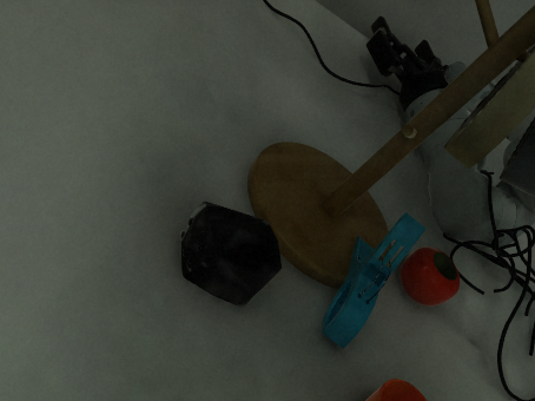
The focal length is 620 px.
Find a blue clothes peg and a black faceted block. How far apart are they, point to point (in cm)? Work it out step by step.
Blue clothes peg: at (368, 283), depth ≈ 51.8 cm
Black faceted block: at (237, 245), depth ≈ 44.5 cm
Offset across the image ≈ 11.1 cm
Depth offset = 51.8 - 44.5 = 7.3 cm
Distance = √(offset across the image² + depth offset²) = √(11.1² + 7.3²) = 13.3 cm
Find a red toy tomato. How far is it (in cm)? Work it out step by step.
Position in the image: (440, 277)
Edge pixels: (415, 250), (442, 302)
Span in pixels = √((442 - 415)² + (302 - 250)²) = 59 px
Physical span ≈ 5.5 cm
Distance = focal length × physical span / span in pixels = 620 × 5.5 / 59 = 57.8 cm
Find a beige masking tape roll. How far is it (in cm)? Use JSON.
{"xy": [507, 94], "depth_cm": 41.6}
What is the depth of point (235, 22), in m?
0.718
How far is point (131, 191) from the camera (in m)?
0.479
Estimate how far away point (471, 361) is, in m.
0.609
